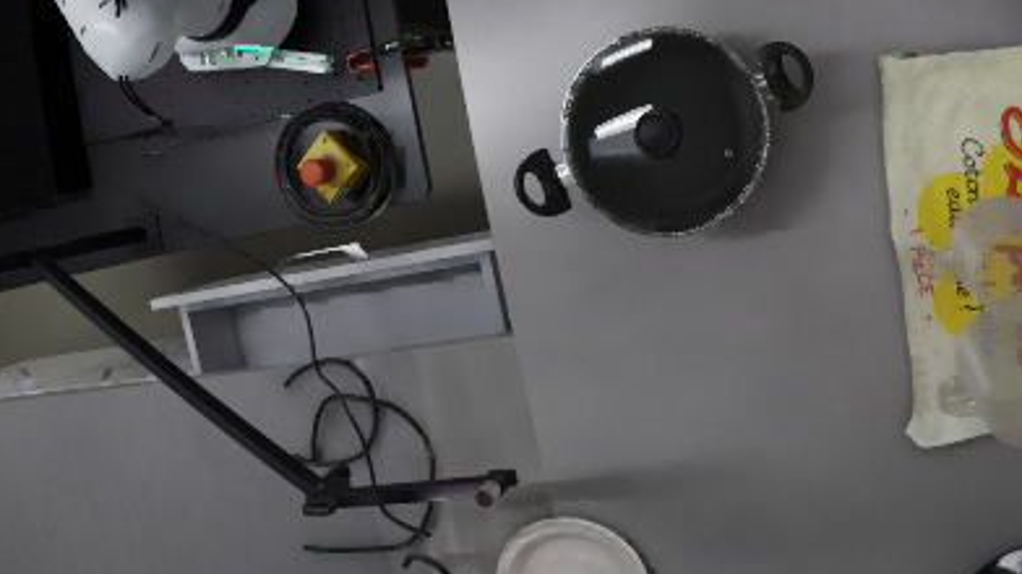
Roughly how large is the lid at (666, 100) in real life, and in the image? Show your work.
True span ≈ 24.4 cm
Edge pixels: (666, 26), (666, 237)
Span in the image = 237 − 26 = 211 px
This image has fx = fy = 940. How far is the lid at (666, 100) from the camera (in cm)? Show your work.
Depth = focal length × true span ÷ span in the image = 940 × 24.4 ÷ 211 = 108.7 cm
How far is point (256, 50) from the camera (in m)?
1.229
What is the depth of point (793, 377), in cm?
120.0
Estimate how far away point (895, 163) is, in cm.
113.4
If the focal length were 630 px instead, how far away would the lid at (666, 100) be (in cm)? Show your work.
Depth = focal length × true span ÷ span in the image = 630 × 24.4 ÷ 211 = 72.9 cm
